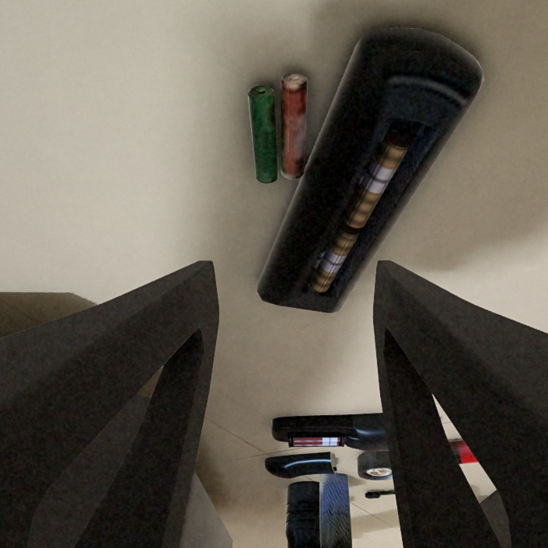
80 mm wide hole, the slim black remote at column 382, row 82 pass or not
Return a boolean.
true
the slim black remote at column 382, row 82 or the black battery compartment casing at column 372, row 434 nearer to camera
the slim black remote
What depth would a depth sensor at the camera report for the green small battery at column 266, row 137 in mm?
187 mm
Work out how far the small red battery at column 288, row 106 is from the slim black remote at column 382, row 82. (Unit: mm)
37 mm
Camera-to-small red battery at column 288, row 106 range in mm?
177 mm
